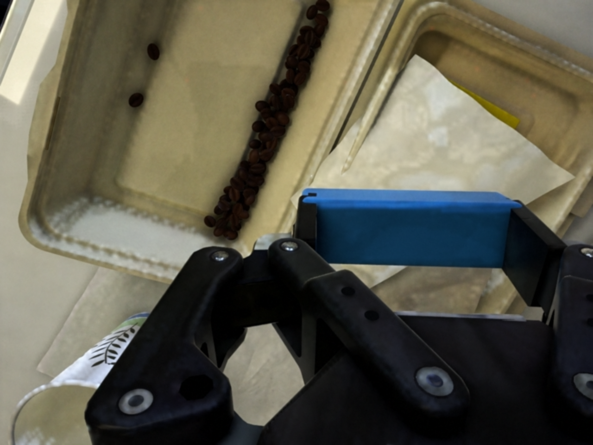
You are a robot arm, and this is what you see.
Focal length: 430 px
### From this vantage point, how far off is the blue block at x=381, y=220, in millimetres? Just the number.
150

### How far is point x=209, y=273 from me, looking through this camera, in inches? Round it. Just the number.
4

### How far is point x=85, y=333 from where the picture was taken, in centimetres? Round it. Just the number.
36

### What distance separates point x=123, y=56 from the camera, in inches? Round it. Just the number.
11

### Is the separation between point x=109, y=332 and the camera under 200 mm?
no

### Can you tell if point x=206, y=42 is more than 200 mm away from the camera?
yes

